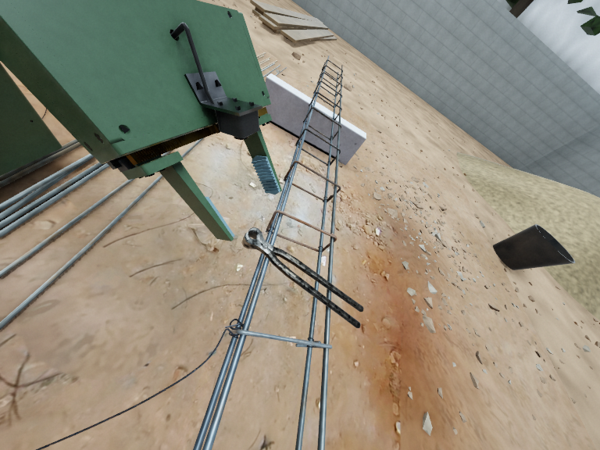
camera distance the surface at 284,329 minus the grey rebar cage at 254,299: 23.5 centimeters
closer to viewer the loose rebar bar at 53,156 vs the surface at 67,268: the surface at 67,268
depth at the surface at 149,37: 10.2 centimeters
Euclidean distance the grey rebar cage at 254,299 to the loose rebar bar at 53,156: 68.8 centimeters
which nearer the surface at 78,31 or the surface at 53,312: the surface at 78,31
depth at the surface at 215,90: 13.5 centimeters
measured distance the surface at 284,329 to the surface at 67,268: 50.5 centimeters
